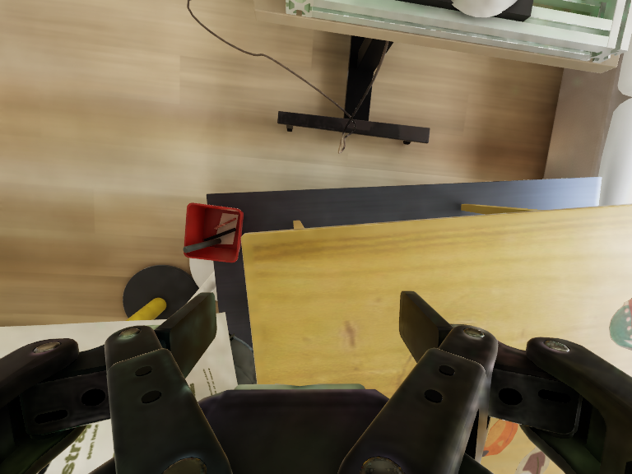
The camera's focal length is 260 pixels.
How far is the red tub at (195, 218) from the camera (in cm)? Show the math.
True span ≈ 13.5 cm
Edges: (209, 259), (216, 205)
Span in pixels = √((216 − 209)² + (259 − 205)²) = 54 px
Depth = focal length × true span / span in pixels = 260 × 13.5 / 54 = 65.0 cm
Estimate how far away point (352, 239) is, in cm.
22.8
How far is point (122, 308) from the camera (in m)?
1.14
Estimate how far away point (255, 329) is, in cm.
23.2
